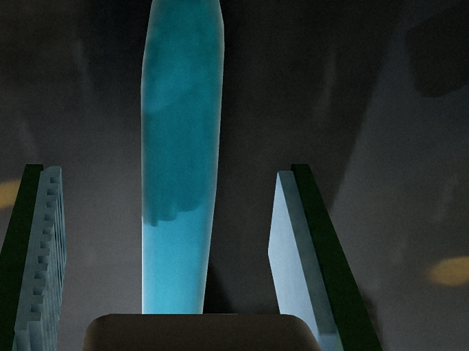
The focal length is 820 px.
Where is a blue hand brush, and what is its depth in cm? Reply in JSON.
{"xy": [191, 48], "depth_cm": 13.1}
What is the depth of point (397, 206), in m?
0.216
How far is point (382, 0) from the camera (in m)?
0.164
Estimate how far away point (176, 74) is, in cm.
13.4
